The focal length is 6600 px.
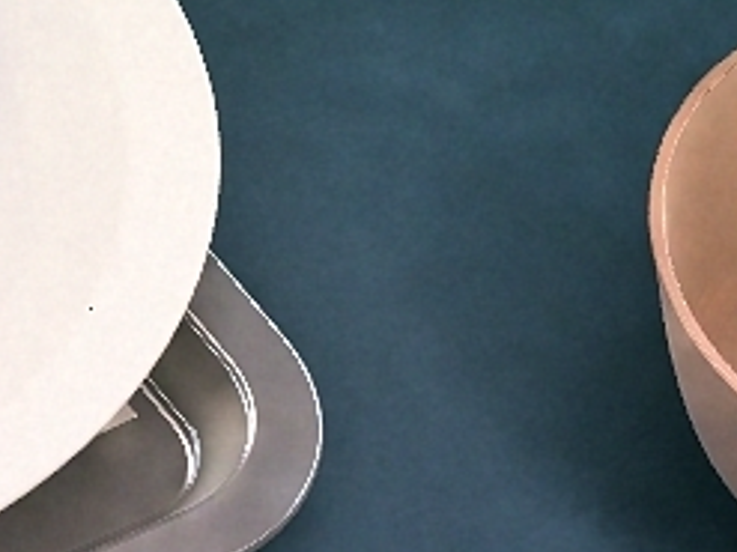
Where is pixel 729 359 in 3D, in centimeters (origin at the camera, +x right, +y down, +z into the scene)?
(6.4, 1.5, 117.3)

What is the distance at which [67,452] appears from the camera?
1.119 m

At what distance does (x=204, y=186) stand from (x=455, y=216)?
0.061 metres

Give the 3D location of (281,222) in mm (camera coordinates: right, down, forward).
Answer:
(-16, -10, 1195)

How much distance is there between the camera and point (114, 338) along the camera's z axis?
3.730ft

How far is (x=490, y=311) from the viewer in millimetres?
1187

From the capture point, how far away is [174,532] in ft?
3.694

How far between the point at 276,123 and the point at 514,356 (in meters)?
0.068

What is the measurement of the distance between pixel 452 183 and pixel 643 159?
37 millimetres

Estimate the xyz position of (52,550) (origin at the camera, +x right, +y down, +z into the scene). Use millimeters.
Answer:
(-54, 47, 1136)

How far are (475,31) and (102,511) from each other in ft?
0.465

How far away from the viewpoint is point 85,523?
114.1 centimetres

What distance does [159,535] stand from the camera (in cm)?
112.5

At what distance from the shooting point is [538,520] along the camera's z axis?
45.51 inches

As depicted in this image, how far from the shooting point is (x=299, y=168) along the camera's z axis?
3.952ft

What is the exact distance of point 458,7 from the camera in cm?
123.7
